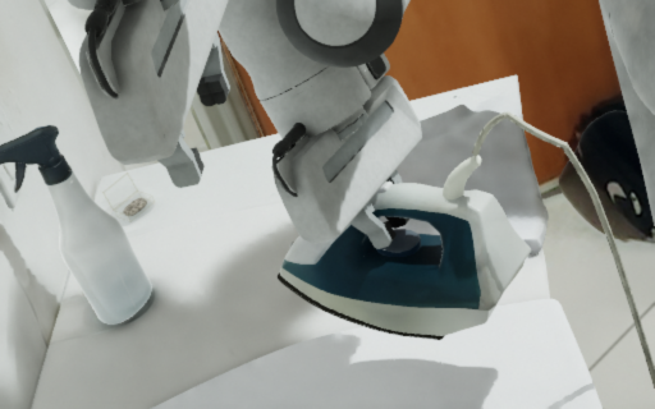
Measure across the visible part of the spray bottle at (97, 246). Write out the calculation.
Actual size ≈ 7.2 cm
Endpoints: (65, 263), (125, 233)
Size in the image = √((125 - 65)² + (263 - 233)²) = 67 px
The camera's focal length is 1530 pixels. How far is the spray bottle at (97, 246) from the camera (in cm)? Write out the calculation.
Depth = focal length × actual size / size in the image = 1530 × 7.2 / 67 = 164.4 cm
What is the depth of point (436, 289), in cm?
131.7
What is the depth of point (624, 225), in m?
2.90
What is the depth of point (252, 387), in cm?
151.5
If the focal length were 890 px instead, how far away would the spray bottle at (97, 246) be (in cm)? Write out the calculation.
Depth = focal length × actual size / size in the image = 890 × 7.2 / 67 = 95.6 cm
